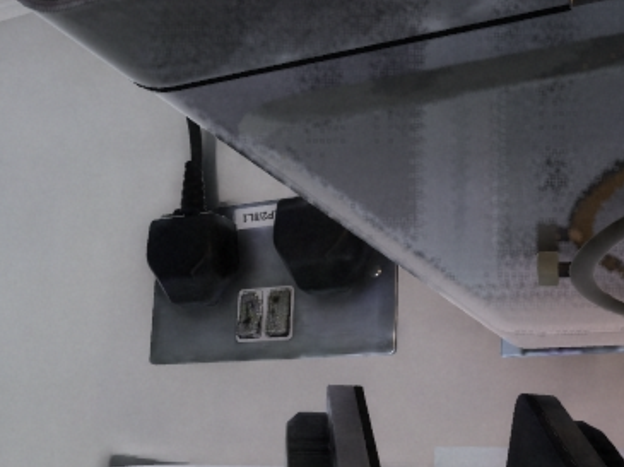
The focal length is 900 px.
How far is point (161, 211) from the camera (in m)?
0.521
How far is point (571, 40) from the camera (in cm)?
12.8
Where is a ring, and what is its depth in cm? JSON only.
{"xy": [551, 276], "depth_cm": 22.2}
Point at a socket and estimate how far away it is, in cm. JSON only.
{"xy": [344, 319], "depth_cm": 44.9}
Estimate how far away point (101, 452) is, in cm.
50.9
